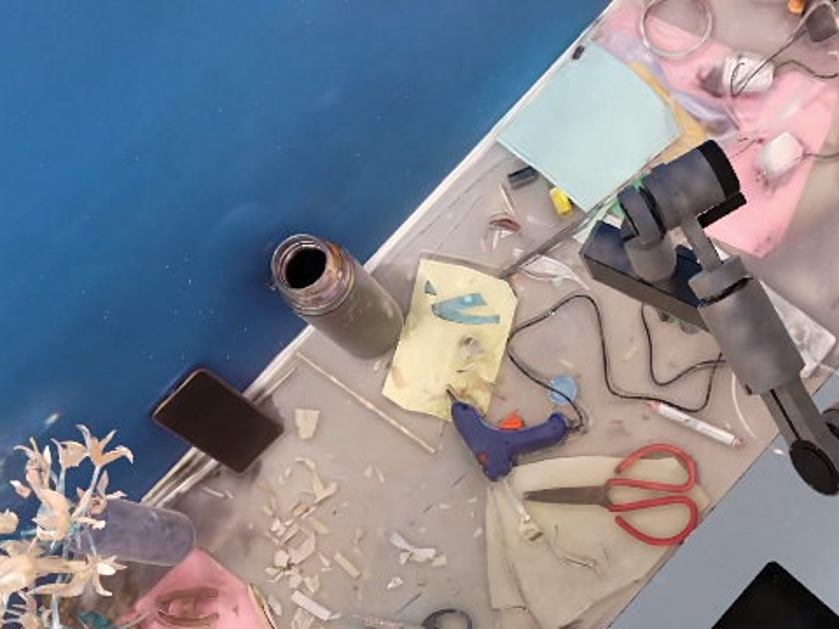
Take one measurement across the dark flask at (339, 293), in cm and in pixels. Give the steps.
Real size ≈ 8.3 cm
Edges: (310, 324), (363, 268)
Size in the image = √((363 - 310)² + (324 - 268)²) = 77 px
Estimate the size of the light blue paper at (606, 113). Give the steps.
Real size ≈ 17.1 cm
Edges: (548, 178), (639, 78)
Size in the image = √((639 - 548)² + (178 - 78)²) = 135 px
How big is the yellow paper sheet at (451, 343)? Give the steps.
Real size ≈ 18.1 cm
Edges: (432, 413), (473, 269)
Size in the image = √((473 - 432)² + (413 - 269)²) = 150 px
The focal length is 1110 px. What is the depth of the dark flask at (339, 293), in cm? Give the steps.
Distance = focal length × real size / size in the image = 1110 × 8.3 / 77 = 119.6 cm
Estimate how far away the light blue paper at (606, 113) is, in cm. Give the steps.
Distance = focal length × real size / size in the image = 1110 × 17.1 / 135 = 140.6 cm
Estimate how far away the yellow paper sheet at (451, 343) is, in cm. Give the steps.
Distance = focal length × real size / size in the image = 1110 × 18.1 / 150 = 133.9 cm
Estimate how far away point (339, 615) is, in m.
1.26
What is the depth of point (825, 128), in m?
1.32
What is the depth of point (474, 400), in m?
1.30
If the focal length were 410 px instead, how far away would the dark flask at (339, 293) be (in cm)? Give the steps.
Distance = focal length × real size / size in the image = 410 × 8.3 / 77 = 44.2 cm
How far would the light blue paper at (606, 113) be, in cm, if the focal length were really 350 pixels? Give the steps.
Distance = focal length × real size / size in the image = 350 × 17.1 / 135 = 44.3 cm
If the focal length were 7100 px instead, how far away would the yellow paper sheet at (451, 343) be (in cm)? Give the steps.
Distance = focal length × real size / size in the image = 7100 × 18.1 / 150 = 856.7 cm
